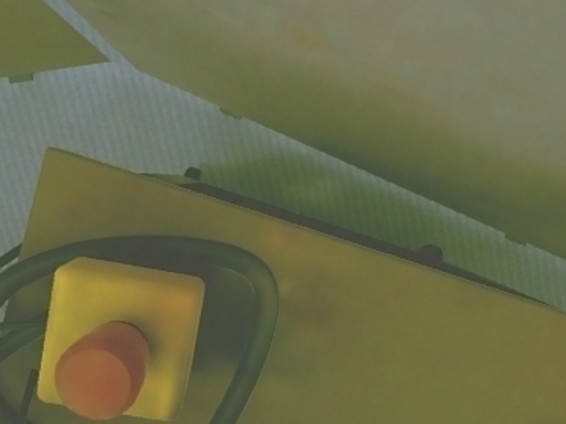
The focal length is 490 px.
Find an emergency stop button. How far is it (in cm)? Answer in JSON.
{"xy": [120, 356], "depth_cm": 20.7}
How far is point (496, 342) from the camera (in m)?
0.318
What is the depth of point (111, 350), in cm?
20.7
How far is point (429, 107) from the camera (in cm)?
33.9
